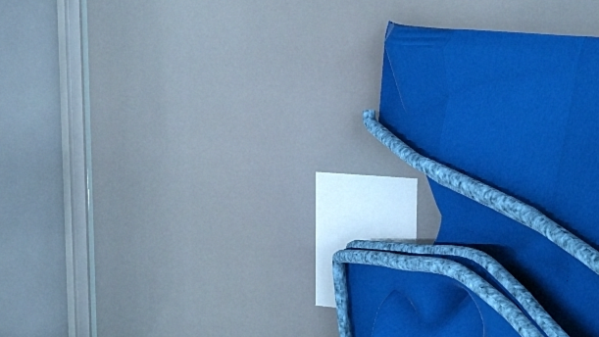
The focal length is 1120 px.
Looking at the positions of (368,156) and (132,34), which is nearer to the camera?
(368,156)

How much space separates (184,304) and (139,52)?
3.49 inches

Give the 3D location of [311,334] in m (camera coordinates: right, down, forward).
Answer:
(0.004, 0.056, 0.379)

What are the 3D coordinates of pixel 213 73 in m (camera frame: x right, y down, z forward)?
(-0.029, -0.032, 0.378)

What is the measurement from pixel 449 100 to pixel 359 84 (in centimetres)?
5.5

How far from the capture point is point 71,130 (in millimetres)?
400

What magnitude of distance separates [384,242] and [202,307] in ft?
0.29

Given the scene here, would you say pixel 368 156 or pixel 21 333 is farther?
pixel 21 333

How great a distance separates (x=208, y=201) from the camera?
0.39 meters

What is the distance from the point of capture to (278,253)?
0.38 m

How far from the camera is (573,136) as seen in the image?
10.48 inches

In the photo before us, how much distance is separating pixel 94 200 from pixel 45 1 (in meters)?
0.07

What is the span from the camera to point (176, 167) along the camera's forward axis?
0.39 meters

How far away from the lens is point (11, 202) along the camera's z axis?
0.38 metres

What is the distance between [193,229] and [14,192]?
0.199 feet

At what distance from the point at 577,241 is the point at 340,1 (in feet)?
0.45

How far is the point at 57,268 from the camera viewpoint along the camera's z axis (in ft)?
1.32

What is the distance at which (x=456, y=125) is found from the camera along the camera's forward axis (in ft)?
1.00

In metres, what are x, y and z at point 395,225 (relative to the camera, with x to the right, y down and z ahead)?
(0.031, 0.019, 0.362)

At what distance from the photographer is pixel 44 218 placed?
15.54 inches

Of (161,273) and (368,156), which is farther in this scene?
(161,273)
